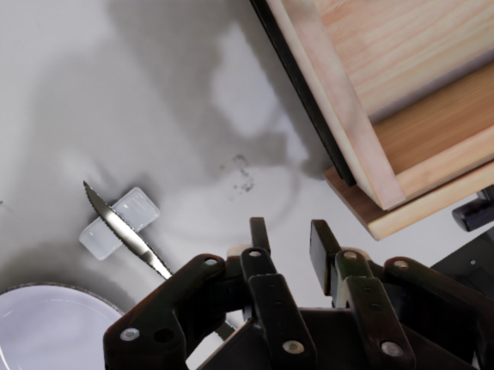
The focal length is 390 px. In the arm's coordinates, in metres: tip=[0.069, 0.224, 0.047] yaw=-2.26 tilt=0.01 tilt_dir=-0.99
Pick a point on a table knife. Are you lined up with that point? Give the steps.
Table knife: pixel (157, 265)
Where the gripper would land: (262, 166)
Gap right in the picture ≈ -0.094 m
Gap up in the picture ≈ -0.089 m
Picture right, in the arm's axes = (cos(yaw), sin(yaw)) = (cos(-2.26), sin(-2.26)) = (-0.636, -0.772)
Picture up, in the arm's axes = (-sin(yaw), cos(yaw)) = (0.772, -0.636)
Move = gap right × picture right + gap up × picture up = -0.094 × (-0.636, -0.772) + (-0.089) × (0.772, -0.636) = (-0.009, 0.129) m
Target = tip + move = (0.069, 0.224) + (-0.009, 0.129) = (0.060, 0.353) m
Length of the move = √((-0.009)² + 0.129²) = 0.129 m
Lined up (within 0.02 m)? 0.129 ≥ 0.02, so no
